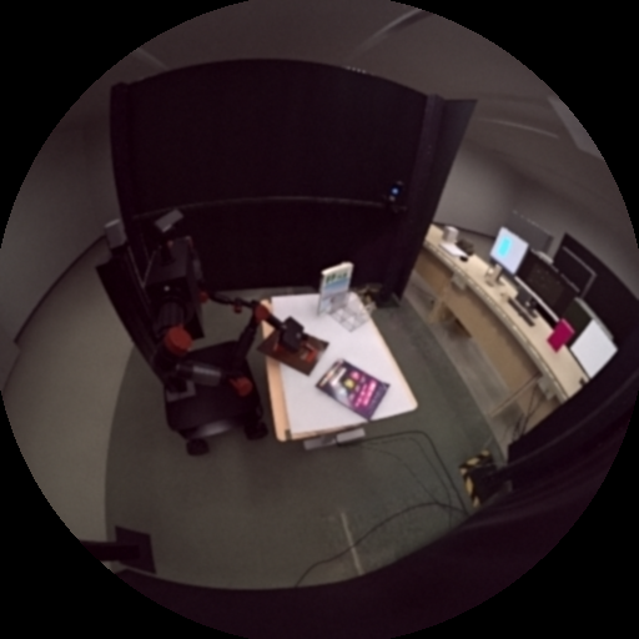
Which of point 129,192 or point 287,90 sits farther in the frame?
point 129,192

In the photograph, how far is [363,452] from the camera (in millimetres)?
1281

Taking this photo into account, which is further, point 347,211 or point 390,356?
point 347,211

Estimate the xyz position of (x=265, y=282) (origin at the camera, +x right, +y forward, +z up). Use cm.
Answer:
(-54.2, 218.4, 36.7)

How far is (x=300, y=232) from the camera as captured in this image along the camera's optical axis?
1.886 metres

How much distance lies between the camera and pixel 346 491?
108.2cm

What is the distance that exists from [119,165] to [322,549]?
2818 mm

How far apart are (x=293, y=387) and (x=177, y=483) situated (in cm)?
108.9

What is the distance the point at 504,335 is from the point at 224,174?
2518 millimetres

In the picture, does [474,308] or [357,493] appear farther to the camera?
[474,308]

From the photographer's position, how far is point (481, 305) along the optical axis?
1596 millimetres

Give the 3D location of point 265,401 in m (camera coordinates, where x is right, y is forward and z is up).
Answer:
(-0.385, 1.494, -0.579)

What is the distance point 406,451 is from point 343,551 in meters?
0.792

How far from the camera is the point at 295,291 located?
246.7 cm

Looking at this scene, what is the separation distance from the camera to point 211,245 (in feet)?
5.754

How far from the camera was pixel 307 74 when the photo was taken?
3.022 feet

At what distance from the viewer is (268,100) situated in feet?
3.373
